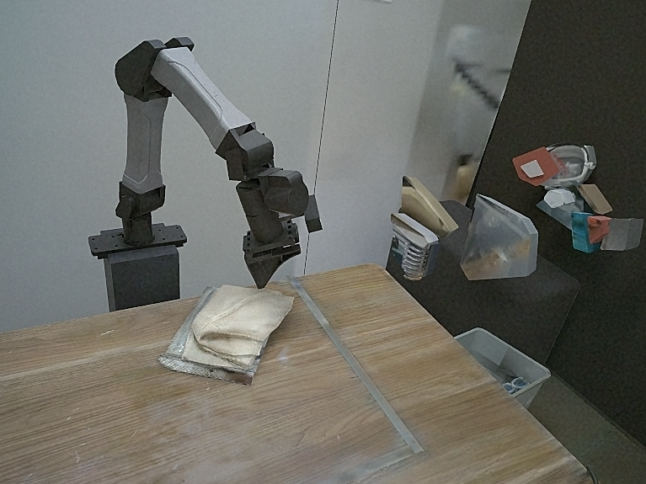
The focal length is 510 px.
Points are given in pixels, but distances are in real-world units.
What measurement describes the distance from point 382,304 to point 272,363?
28.6cm

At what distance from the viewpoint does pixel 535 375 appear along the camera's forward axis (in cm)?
178.9

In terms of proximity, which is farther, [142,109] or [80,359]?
[142,109]

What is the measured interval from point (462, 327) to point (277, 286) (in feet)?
4.165

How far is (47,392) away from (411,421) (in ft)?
1.790

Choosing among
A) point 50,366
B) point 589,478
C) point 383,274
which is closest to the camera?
point 589,478

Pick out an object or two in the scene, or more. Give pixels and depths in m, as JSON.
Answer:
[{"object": "folded beige cloth", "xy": [231, 320], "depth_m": 0.867}]

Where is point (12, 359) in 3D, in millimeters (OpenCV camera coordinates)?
(-485, 184, 794)

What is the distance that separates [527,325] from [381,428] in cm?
134.2

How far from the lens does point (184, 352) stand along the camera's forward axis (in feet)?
2.746

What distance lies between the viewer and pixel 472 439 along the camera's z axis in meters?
0.774

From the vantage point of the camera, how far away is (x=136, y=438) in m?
0.701

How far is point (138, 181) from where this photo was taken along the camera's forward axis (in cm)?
100.4

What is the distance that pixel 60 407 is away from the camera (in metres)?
0.729

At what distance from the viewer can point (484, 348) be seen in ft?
6.274

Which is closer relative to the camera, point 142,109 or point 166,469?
point 166,469

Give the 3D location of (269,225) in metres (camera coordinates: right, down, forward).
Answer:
(-0.094, -0.029, 0.887)

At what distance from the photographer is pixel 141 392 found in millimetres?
771
